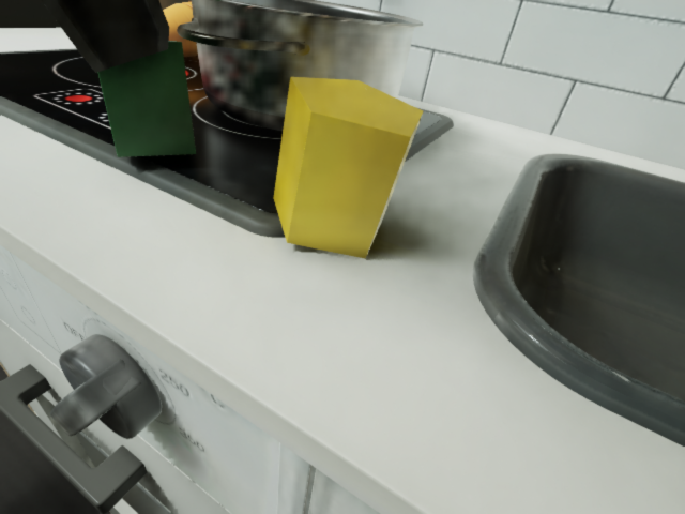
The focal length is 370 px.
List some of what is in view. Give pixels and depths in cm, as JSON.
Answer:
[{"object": "yellow block", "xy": [318, 197], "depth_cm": 10.0}, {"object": "oven knob", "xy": [105, 395], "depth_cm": 12.2}]

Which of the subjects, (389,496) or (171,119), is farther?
(171,119)

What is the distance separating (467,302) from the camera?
103 mm

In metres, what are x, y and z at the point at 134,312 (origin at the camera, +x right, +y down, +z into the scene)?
(-0.049, 0.013, 0.086)

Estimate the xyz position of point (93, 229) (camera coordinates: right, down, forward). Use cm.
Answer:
(-7.4, -0.8, 10.9)

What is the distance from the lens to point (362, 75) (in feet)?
0.554

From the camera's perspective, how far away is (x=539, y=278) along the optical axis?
0.217 metres

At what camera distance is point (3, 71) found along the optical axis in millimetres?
212

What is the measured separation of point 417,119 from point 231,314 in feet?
0.233

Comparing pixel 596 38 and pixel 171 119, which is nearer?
pixel 171 119

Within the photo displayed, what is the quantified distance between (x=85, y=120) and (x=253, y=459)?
0.163 m

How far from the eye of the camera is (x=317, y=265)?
109 mm

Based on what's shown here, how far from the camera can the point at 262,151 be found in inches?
6.46

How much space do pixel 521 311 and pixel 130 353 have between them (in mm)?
130

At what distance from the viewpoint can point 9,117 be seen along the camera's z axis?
16.7 centimetres

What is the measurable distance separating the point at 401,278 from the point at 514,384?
4.0cm

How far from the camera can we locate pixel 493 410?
0.252 ft

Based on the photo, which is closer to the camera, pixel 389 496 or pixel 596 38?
pixel 389 496
